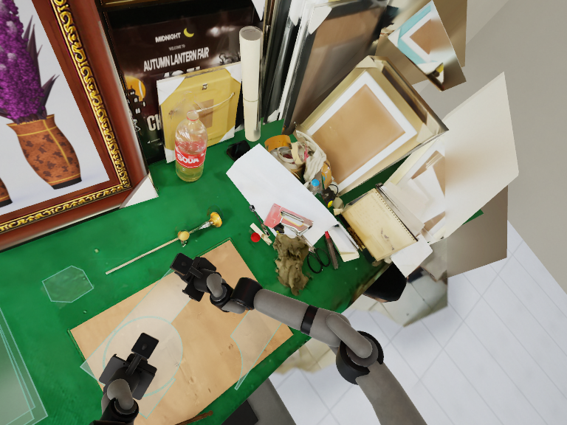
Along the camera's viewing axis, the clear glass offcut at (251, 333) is 90cm out.
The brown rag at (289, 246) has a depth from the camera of 102cm.
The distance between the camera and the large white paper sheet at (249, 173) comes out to 110cm.
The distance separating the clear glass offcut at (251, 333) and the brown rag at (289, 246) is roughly 28cm.
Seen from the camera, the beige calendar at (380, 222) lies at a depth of 103cm.
